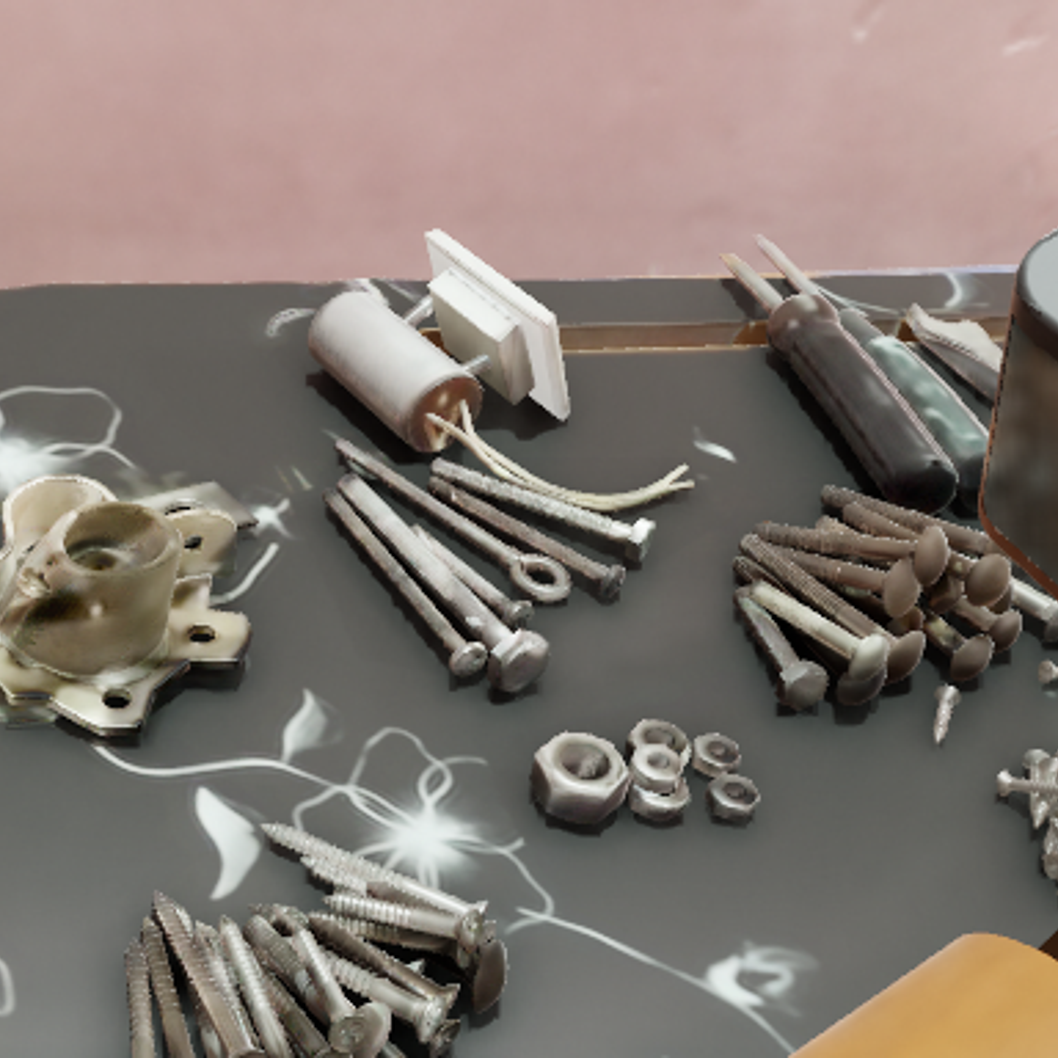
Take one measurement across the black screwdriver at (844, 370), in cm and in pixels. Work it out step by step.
True span: about 2.1 cm
Endpoints: (812, 396), (867, 354)
Span in pixels = sqrt((867 - 812)^2 + (396 - 354)^2) = 69 px
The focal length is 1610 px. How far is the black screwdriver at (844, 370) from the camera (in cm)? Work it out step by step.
Depth = focal length * true span / span in pixels = 1610 * 2.1 / 69 = 49.0 cm
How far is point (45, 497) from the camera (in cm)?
39.5
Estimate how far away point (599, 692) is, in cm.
39.8
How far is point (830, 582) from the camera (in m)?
0.43
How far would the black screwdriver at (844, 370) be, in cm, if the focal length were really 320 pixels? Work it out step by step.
Depth = focal length * true span / span in pixels = 320 * 2.1 / 69 = 9.7 cm
